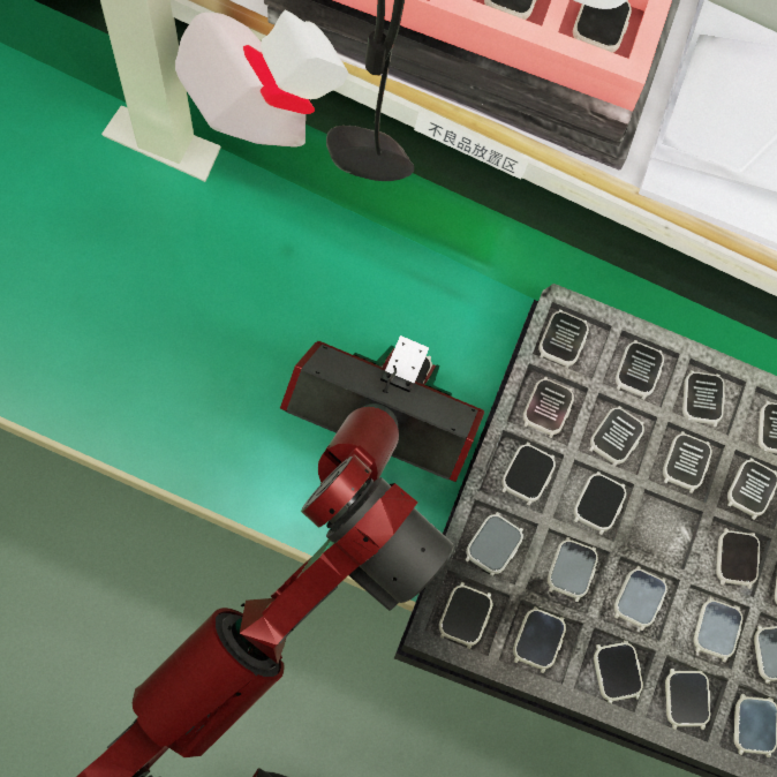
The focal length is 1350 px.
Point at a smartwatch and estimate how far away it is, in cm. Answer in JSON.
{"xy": [741, 566], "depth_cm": 122.8}
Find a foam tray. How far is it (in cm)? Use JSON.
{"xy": [406, 659], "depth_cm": 121.2}
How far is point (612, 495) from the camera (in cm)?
122.7
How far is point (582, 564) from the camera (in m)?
1.205
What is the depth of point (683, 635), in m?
1.214
